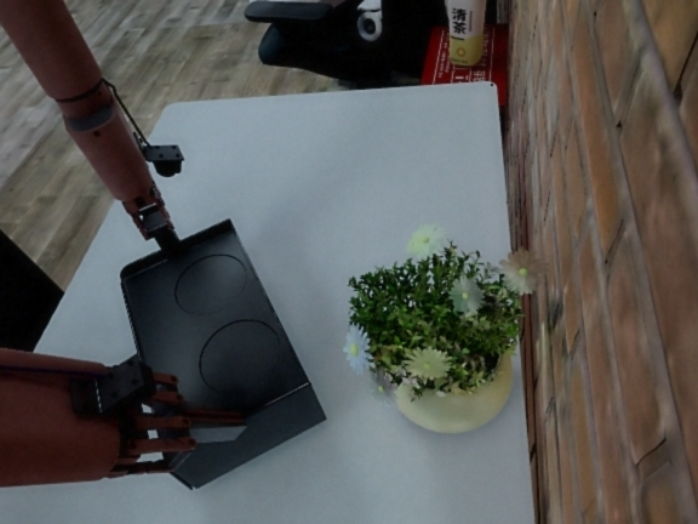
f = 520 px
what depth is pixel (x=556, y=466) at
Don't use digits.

Four hundred thirty-five millimetres.

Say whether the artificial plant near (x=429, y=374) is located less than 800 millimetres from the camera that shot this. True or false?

True.

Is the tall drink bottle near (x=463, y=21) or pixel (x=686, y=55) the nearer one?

Pixel (x=686, y=55).

